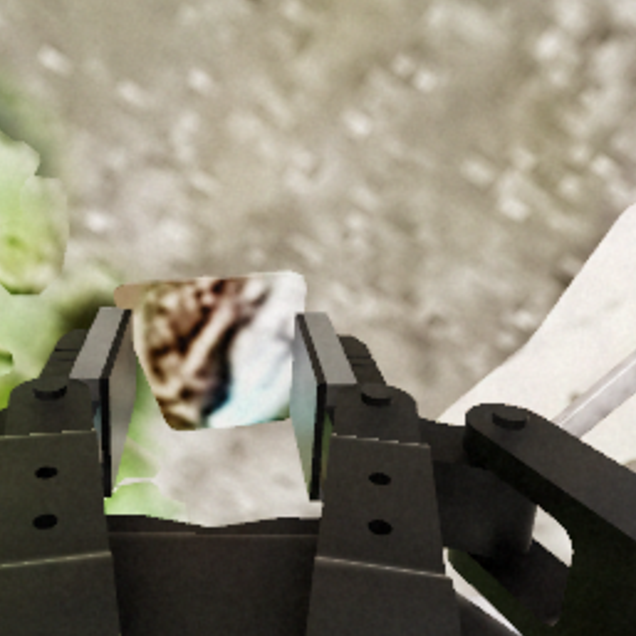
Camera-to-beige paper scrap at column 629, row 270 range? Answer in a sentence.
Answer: In camera coordinates, the beige paper scrap at column 629, row 270 has a depth of 192 mm.
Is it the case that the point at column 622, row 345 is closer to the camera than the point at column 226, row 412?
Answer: no
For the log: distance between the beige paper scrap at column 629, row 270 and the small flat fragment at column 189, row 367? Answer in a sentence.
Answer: The segment joining the beige paper scrap at column 629, row 270 and the small flat fragment at column 189, row 367 has a length of 111 mm.
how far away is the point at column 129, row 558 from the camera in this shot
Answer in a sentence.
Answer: The depth at the point at column 129, row 558 is 79 mm.
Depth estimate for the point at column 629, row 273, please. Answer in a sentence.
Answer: The camera's distance to the point at column 629, row 273 comes out to 193 mm.
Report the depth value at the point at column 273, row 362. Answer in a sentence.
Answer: By my estimate, the point at column 273, row 362 is 155 mm from the camera.
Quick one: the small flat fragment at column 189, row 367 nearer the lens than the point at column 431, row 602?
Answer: no
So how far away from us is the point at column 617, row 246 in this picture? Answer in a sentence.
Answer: The estimated depth of the point at column 617, row 246 from the camera is 190 mm.
